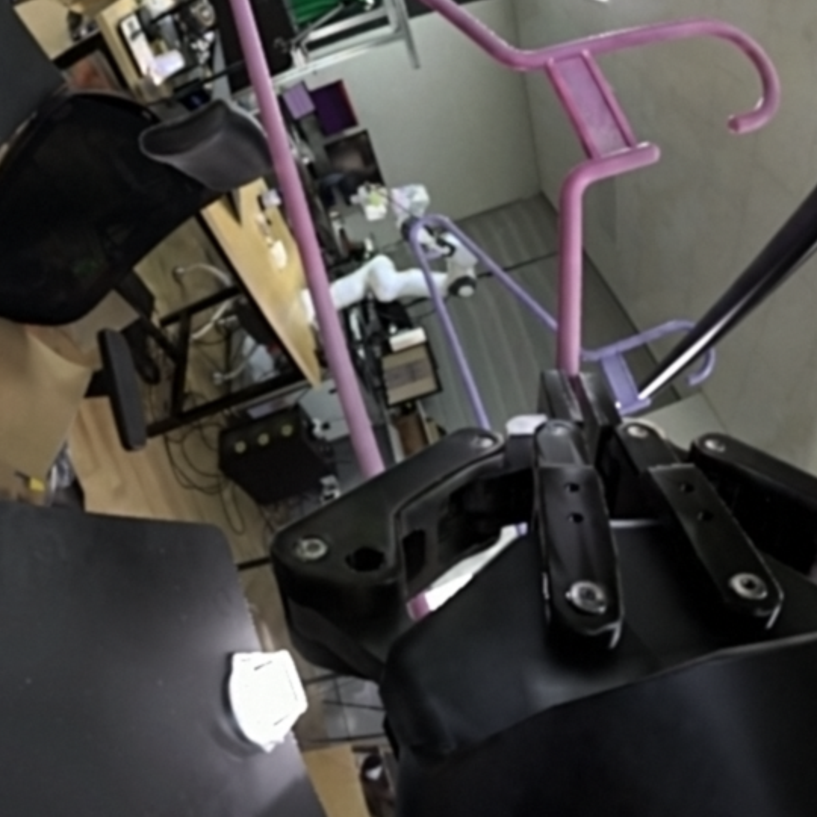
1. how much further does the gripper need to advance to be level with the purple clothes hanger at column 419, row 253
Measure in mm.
309 millimeters.
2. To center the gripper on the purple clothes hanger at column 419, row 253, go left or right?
Left.
